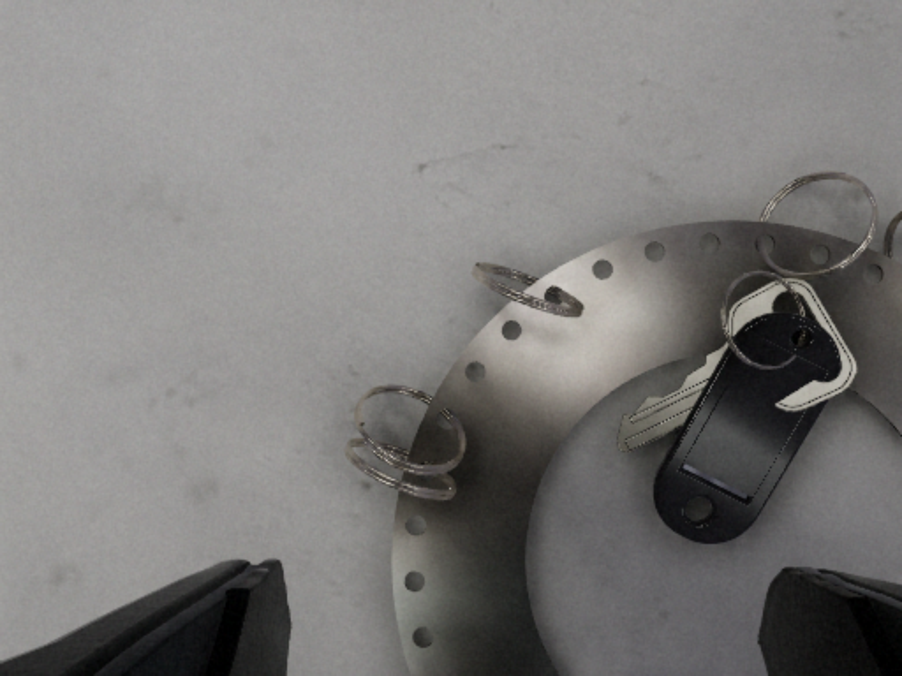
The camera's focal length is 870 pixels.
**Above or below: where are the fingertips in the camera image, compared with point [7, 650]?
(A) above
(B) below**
A

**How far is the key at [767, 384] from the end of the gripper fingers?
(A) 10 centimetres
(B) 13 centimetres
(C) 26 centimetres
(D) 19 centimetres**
A

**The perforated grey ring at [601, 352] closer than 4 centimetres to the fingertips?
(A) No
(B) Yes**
A

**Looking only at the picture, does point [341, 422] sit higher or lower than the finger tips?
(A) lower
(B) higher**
B

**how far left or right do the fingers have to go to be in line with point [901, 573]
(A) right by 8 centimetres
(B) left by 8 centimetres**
A

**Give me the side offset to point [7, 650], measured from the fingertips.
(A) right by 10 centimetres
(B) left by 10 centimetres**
B

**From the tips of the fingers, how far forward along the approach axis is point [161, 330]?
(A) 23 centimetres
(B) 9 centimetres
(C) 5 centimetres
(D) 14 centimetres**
B

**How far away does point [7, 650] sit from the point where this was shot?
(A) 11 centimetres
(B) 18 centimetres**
B

